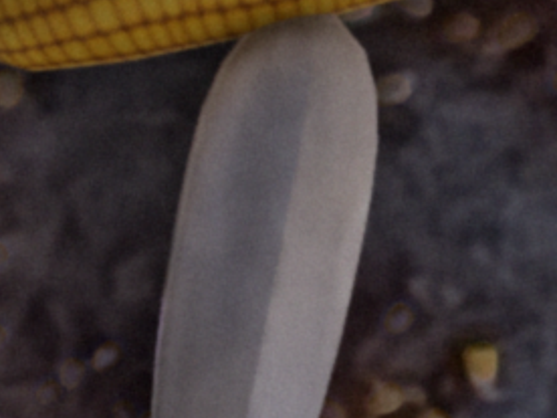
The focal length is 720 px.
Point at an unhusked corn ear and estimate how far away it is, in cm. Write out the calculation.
Pixel: (277, 334)
Endpoints: (171, 246), (352, 282)
Size in the image = √((352 - 171)² + (282 - 246)²) = 185 px
Physical size ≈ 4.2 cm
Depth = focal length × physical size / size in the image = 720 × 4.2 / 185 = 16.3 cm
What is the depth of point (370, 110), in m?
0.157
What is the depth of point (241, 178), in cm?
14.9
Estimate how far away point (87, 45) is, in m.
0.158
